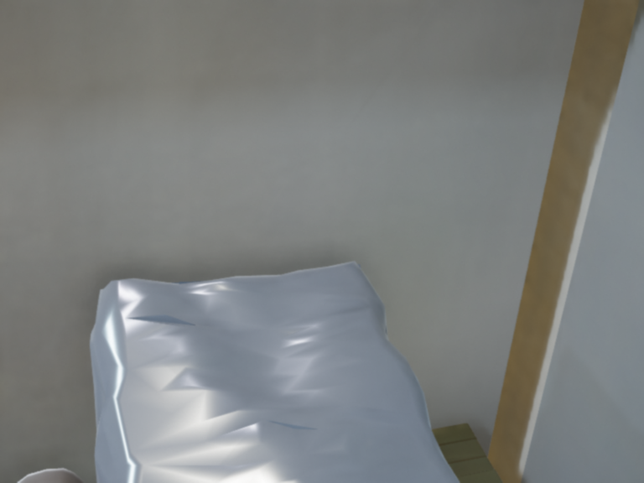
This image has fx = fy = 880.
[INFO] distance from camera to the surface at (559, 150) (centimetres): 52.8
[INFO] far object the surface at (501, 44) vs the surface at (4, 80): surface at (501, 44)
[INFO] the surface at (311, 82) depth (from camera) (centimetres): 41.2
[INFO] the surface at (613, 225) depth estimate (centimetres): 47.8
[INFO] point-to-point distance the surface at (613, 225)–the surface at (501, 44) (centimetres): 12.1
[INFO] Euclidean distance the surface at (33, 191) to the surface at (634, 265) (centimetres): 30.3
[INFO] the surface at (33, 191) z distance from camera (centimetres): 39.6
